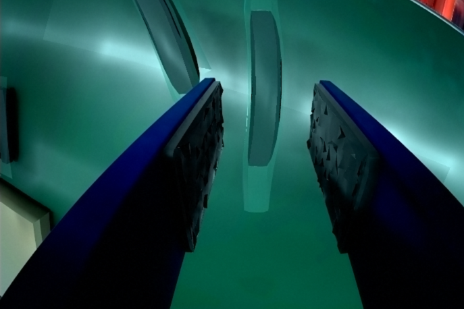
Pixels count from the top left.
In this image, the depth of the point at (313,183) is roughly 8.1 in.
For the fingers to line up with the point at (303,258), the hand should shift 1.5 in right.
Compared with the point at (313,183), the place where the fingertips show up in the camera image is higher.
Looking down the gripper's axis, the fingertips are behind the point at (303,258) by 2.7 in.
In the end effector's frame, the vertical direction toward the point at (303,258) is down.
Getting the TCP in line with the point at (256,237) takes 0.2 in left and 5.6 in down.
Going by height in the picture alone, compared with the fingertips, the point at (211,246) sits lower.
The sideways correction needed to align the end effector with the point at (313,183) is 1.6 in right.
